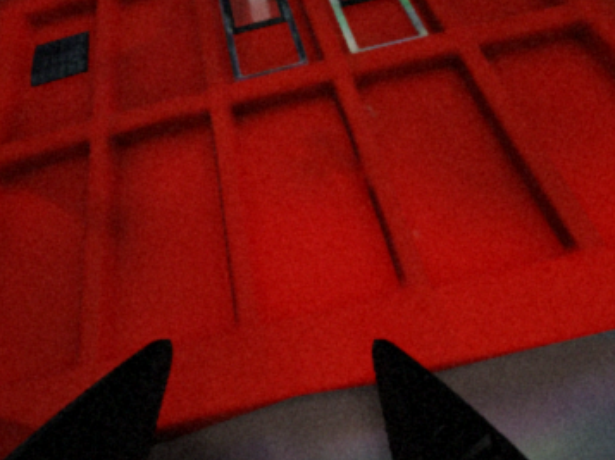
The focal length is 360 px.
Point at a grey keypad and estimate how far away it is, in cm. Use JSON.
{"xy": [59, 52], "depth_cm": 30.5}
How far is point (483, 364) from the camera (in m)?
0.153
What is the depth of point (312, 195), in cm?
21.6
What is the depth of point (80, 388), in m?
0.174
